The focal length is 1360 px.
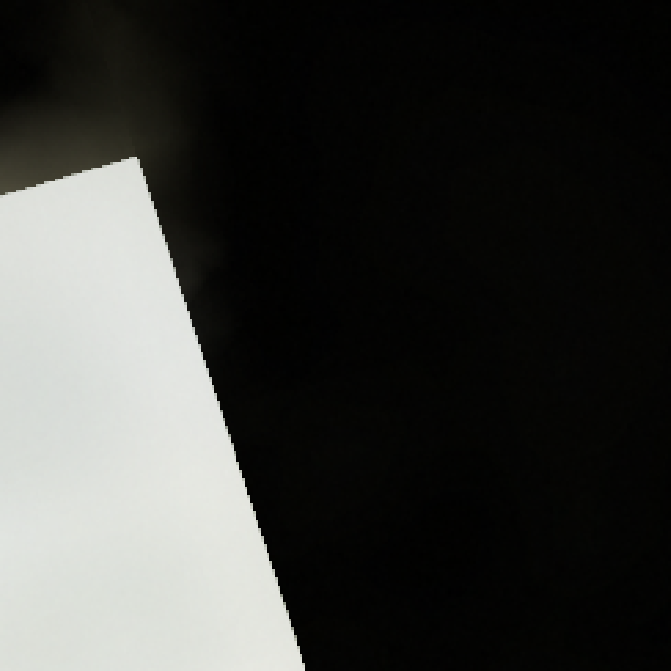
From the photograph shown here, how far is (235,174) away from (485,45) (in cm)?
35.4

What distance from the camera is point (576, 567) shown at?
2.04 metres

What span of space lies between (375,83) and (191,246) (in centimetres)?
31.7

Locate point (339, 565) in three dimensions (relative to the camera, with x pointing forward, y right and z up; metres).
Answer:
(2.004, 0.006, -0.340)

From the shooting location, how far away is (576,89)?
1.78 metres

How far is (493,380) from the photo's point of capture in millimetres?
1917

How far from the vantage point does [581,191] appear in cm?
182.9

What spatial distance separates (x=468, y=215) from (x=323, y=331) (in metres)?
0.25

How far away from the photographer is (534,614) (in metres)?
2.07

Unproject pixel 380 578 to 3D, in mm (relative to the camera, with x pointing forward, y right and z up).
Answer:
(2019, 68, -363)

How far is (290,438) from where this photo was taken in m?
1.92

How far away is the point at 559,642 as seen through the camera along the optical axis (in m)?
2.09

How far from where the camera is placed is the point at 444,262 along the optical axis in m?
1.85

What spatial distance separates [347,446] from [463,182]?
40.6 cm

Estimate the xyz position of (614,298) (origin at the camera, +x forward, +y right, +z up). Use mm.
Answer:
(1888, 381, 49)

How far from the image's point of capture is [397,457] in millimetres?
1948

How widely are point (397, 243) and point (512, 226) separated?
155 mm
